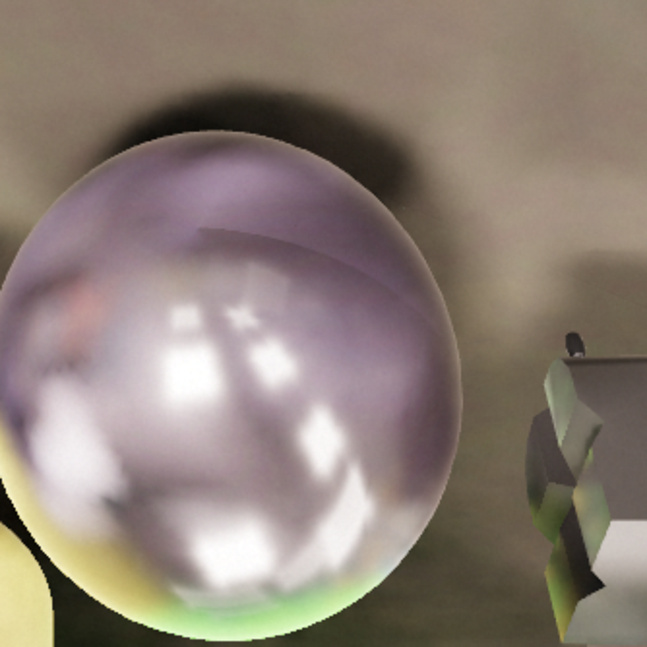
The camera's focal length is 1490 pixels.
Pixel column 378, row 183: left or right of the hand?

right

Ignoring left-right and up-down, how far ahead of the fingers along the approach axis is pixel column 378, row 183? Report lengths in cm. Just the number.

1.9

